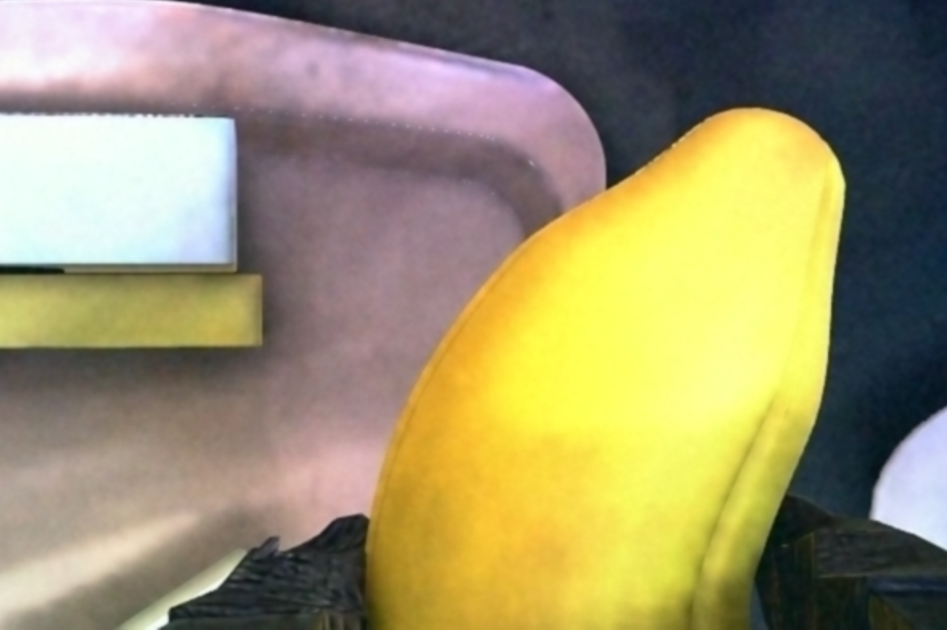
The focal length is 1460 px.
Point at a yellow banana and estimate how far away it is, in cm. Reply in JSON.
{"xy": [642, 484], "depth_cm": 12.0}
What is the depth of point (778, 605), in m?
0.142
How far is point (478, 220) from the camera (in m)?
0.249
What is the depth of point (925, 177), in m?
0.262
